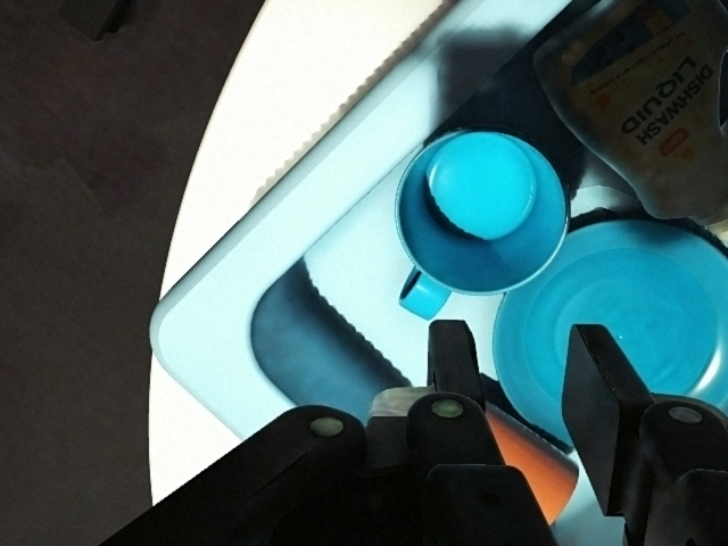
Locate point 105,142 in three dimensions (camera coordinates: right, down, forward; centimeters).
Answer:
(-45.5, -22.9, 145.9)

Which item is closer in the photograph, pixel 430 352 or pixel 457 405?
pixel 457 405

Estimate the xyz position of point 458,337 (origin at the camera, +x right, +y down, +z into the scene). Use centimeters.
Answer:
(1.8, 1.2, 15.8)

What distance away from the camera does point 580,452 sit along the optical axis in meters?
0.159

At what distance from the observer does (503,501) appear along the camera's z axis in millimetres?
96

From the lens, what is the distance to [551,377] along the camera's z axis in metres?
0.332

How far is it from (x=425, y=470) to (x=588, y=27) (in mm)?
198

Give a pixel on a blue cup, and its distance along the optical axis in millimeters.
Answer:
(481,181), 311 millimeters

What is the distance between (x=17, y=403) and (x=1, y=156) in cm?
49.9

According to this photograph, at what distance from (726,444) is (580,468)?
242 millimetres

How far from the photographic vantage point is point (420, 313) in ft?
0.973

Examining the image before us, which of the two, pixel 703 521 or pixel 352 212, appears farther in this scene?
pixel 352 212

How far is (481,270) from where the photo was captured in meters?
0.301

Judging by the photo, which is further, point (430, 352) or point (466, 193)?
point (466, 193)

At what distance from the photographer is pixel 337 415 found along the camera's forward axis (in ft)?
0.405

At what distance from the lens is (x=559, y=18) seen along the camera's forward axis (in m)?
0.290

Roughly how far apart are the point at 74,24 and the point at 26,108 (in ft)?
0.764

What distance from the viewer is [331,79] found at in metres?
0.349
